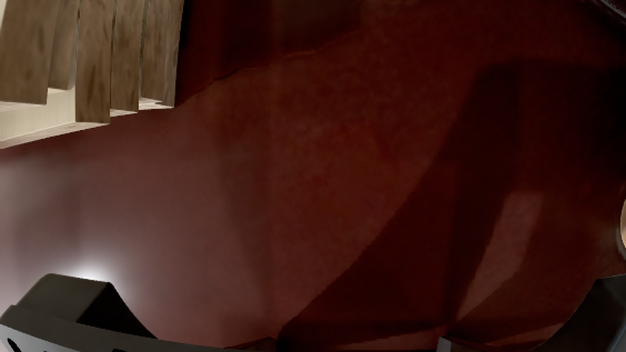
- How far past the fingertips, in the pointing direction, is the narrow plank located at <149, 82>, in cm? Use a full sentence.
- The axial distance from the jaws to the narrow plank located at <149, 82> is 1.2 centimeters.
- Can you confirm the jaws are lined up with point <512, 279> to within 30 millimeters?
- No
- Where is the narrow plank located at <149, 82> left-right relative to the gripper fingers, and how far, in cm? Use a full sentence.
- The sideways correction needed to align the end effector with the narrow plank located at <149, 82> is 7.6 centimeters left.
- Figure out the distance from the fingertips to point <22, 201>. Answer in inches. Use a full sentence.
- Right now, point <22, 201> is 8.2 inches from the gripper tips.
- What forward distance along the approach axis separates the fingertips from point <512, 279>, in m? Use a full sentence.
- Along the gripper's pointing direction, point <512, 279> lies ahead of the fingertips by 0.011 meters.
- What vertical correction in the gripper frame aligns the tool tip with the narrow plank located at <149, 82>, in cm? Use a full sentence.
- The gripper's vertical error to the narrow plank located at <149, 82>, expressed in its own frame, is 11.6 centimeters up.
